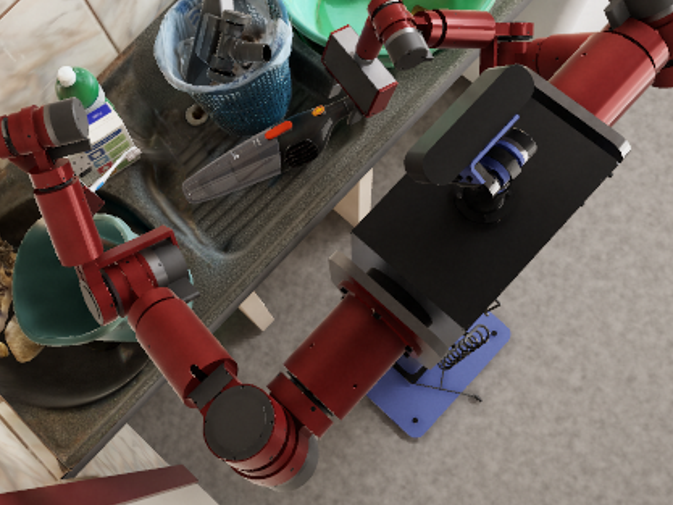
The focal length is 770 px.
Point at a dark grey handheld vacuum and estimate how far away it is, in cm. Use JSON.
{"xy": [309, 142], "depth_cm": 151.5}
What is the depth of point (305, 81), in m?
1.631
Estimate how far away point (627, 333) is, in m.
2.162
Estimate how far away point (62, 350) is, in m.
1.689
